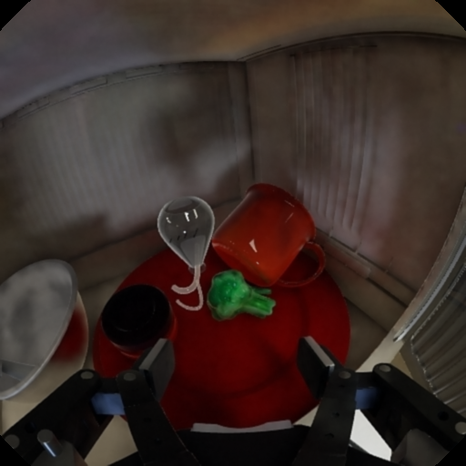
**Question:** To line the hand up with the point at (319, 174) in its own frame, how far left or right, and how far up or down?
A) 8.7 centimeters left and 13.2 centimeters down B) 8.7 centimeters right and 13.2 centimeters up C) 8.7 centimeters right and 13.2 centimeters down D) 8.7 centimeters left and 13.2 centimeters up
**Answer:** B

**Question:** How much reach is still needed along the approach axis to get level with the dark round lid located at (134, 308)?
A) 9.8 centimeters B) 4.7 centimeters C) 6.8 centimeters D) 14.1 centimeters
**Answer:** B

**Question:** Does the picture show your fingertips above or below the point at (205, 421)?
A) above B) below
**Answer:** A

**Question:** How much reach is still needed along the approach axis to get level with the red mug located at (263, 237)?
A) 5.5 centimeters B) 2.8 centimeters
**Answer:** A

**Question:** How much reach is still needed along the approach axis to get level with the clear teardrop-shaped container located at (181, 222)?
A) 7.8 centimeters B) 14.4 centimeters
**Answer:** A

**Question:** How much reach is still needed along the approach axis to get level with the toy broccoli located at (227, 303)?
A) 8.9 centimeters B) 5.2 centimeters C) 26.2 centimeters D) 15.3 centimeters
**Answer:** B

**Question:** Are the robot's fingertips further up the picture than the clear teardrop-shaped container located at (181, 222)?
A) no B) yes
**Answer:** A

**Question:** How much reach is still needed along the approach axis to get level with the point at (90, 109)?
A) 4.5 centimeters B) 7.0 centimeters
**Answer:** A

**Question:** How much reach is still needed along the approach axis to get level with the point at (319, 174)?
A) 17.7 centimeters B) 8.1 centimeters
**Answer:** B

